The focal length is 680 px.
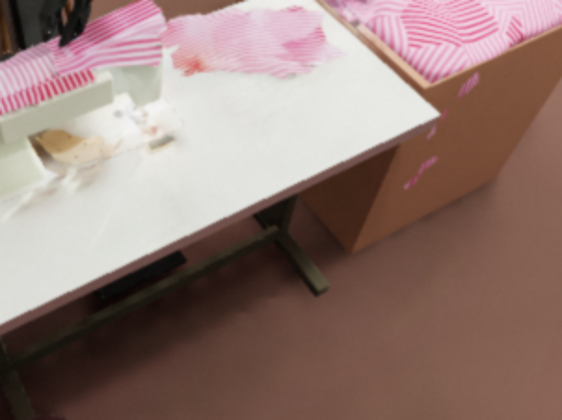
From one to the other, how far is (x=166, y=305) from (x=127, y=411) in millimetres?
335

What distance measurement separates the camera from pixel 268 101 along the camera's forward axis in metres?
1.561

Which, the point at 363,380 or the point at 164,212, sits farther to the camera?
the point at 363,380

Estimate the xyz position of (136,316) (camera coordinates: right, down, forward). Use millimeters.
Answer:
(-431, 320, 2002)

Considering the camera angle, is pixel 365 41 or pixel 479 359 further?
pixel 479 359

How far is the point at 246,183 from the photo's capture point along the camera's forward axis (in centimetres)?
141.8

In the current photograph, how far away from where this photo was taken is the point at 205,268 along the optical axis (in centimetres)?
204.1

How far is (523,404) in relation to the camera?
6.740 ft

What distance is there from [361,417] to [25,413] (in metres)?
0.910

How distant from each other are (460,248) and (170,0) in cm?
155.3

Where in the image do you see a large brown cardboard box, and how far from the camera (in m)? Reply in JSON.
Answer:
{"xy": [497, 127], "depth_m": 2.128}

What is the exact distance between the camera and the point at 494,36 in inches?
68.54

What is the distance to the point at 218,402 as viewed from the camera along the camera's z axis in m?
1.902

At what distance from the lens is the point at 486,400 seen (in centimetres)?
204.2

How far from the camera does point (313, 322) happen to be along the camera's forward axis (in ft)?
6.853

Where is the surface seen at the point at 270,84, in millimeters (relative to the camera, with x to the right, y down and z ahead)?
(-26, -296, 1593)

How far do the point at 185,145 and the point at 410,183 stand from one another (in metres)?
0.833

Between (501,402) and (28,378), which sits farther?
(501,402)
